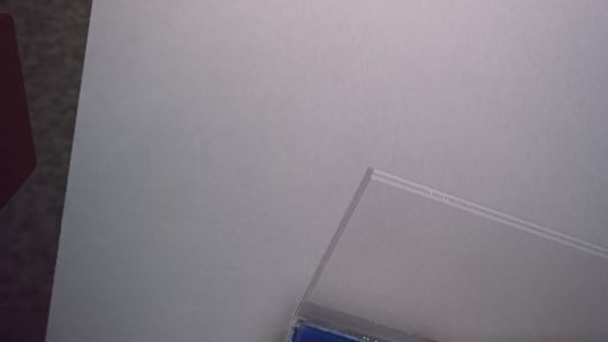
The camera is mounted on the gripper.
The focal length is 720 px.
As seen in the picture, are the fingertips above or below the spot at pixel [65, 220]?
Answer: Above.
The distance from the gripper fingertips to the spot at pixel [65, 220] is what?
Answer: 22.6 cm.
